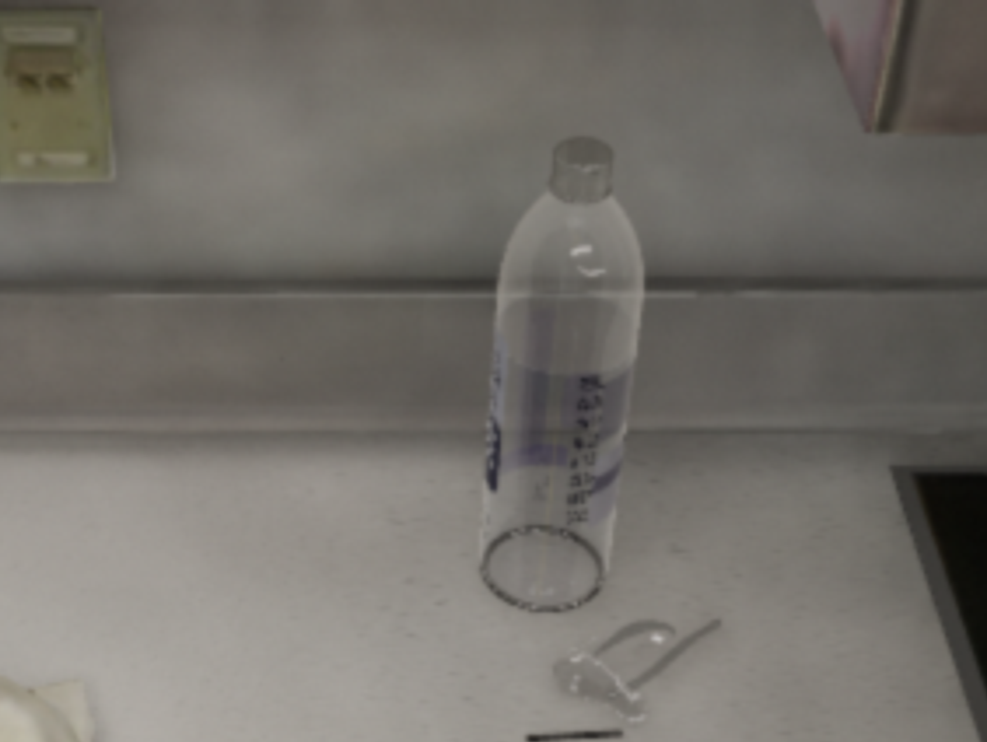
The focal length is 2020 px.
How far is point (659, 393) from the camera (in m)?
1.31
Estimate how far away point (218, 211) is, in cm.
125.0
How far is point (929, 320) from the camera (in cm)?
127.2
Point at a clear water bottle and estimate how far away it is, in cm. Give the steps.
Position in the image: (589, 309)
Edges: (490, 391), (629, 404)
Span in the image = √((629 - 490)² + (404 - 391)²) = 140 px
True span ≈ 7.6 cm
Depth = focal length × true span / span in the image = 2020 × 7.6 / 140 = 109.7 cm
